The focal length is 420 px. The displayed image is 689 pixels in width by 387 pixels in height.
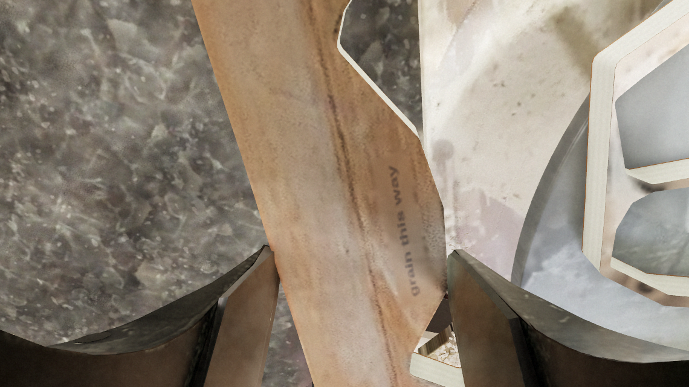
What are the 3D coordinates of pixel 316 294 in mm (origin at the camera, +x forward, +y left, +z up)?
(147, 10, -35)

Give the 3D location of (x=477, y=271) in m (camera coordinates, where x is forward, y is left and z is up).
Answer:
(0.116, -0.037, -0.022)

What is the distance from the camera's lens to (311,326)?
15.3 centimetres

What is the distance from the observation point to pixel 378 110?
0.389 ft

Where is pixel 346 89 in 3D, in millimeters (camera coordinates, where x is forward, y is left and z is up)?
(117, -1, 29)

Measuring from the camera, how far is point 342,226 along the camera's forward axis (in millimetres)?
135

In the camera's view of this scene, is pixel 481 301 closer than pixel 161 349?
No

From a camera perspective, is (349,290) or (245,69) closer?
(245,69)

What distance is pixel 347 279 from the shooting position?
0.144 meters

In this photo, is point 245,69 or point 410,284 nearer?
point 245,69

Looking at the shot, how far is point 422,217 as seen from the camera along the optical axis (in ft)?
0.433

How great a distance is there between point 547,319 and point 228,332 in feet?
0.222

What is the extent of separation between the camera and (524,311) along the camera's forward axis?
0.088 m

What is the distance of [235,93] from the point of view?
0.390 feet

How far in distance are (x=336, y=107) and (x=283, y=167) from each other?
0.081ft

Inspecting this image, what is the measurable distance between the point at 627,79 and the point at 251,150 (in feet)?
0.352

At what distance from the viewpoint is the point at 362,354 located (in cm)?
15.7

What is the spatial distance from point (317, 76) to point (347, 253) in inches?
2.28

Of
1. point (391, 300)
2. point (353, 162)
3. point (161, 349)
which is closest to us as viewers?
point (161, 349)

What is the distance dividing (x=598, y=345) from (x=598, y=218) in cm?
7.8

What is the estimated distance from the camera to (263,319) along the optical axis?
0.127 meters

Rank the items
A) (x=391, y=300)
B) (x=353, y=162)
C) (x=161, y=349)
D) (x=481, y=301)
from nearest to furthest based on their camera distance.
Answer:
(x=161, y=349)
(x=481, y=301)
(x=353, y=162)
(x=391, y=300)

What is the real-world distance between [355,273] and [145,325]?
0.240ft
